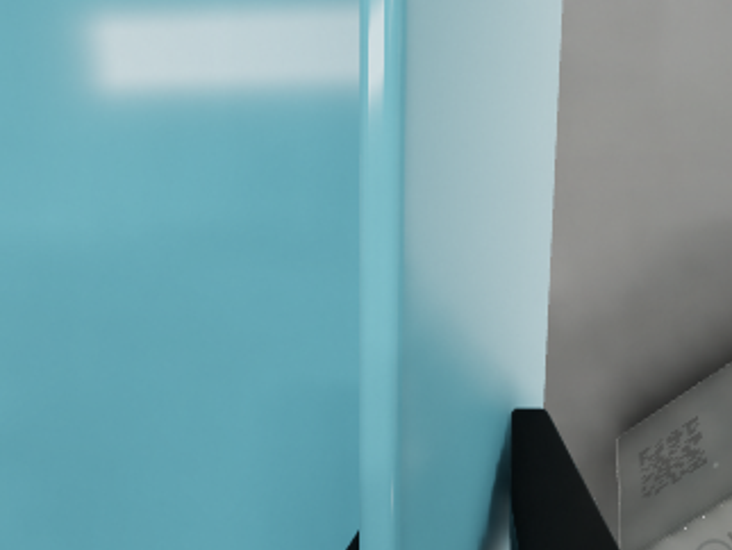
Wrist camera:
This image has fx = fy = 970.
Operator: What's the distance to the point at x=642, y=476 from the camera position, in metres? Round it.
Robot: 0.33 meters
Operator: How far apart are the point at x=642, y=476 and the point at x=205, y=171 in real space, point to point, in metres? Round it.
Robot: 0.22 meters
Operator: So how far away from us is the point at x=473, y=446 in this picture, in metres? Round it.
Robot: 0.09 meters
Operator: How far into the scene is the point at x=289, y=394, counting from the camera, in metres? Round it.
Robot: 0.17 meters
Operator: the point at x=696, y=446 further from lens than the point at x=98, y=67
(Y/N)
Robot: Y
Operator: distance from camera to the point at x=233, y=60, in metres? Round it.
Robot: 0.16 meters
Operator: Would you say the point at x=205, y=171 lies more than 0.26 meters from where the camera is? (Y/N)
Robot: N
